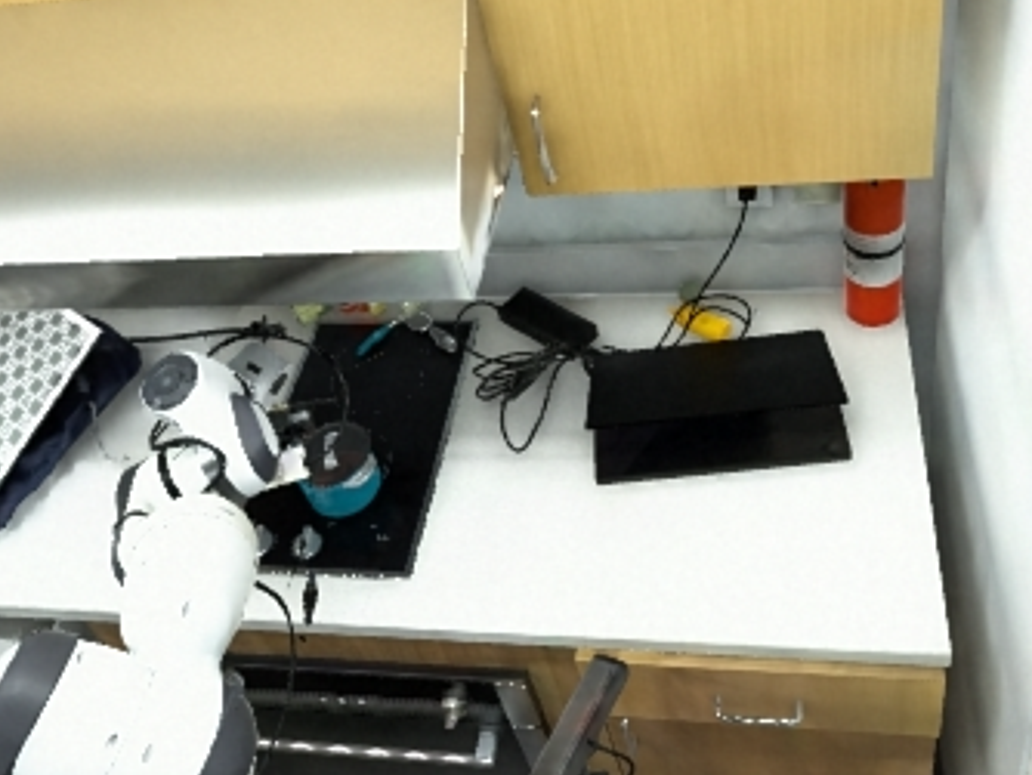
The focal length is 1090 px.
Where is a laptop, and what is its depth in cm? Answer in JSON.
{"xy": [709, 390], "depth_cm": 153.3}
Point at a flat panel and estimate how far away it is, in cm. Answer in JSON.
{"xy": [23, 362], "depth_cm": 185.1}
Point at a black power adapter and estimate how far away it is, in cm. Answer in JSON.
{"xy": [573, 331], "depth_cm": 174.5}
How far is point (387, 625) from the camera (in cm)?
144.2
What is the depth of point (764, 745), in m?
1.55
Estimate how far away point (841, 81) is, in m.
1.10
